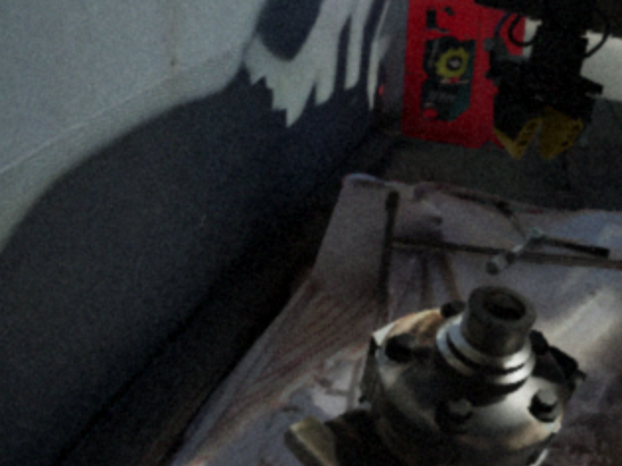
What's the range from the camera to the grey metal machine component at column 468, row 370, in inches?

The grey metal machine component at column 468, row 370 sits about 7.5 inches away.

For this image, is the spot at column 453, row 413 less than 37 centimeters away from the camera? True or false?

true

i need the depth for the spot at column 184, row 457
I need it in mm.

Maybe 311 millimeters.

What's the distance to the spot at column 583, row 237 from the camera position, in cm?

Somewhere near 52.9 centimeters.

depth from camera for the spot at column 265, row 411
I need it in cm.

I'd say 34.8 centimeters.

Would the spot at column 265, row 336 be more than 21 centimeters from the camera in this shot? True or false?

true

